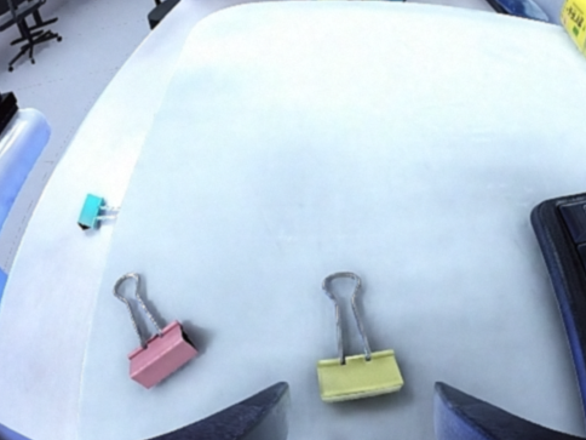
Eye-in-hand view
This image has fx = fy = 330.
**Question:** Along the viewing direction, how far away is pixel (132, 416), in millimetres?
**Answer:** 103 mm

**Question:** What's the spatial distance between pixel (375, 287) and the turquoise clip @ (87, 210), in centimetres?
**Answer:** 21.5 cm

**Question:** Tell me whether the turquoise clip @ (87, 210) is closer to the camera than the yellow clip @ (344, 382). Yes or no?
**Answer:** No

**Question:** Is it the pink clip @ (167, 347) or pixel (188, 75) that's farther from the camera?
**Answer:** Pixel (188, 75)

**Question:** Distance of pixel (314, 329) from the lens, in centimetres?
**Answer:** 11.7 cm

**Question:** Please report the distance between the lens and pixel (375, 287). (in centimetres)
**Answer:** 12.2 cm

